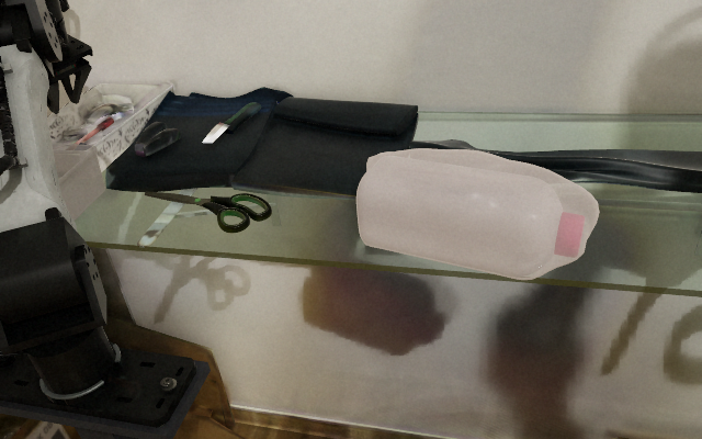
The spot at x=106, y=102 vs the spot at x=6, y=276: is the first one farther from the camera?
Yes

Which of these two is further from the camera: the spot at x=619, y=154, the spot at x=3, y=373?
The spot at x=619, y=154

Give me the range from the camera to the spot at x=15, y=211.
47.9 cm

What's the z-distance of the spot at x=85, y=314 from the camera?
48.8 cm

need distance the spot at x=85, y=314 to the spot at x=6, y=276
6.9 cm

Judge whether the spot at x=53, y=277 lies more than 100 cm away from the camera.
No

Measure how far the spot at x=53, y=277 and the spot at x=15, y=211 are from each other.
7.0 cm

